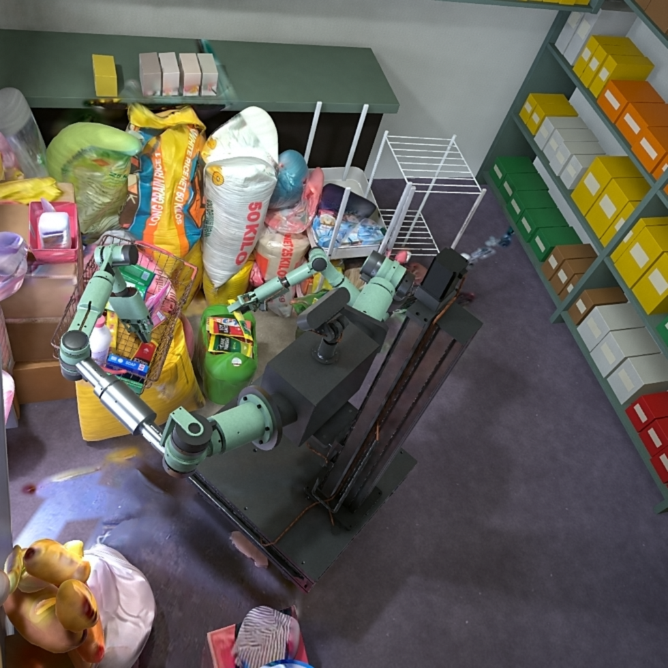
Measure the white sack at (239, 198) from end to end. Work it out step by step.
True size: about 58.2 cm
Edge pixels: (239, 112), (240, 269)
Size in pixels = sqrt((240 - 239)^2 + (269 - 112)^2) = 157 px
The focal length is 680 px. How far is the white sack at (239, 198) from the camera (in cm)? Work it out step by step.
Distance = focal length * true size / size in pixels = 680 * 58.2 / 157 = 252.1 cm
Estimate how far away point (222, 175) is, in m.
2.273
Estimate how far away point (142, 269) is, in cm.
218.2
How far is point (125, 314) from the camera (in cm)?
198.5
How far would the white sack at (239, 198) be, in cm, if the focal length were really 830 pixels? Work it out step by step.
Distance = focal length * true size / size in pixels = 830 * 58.2 / 157 = 307.7 cm
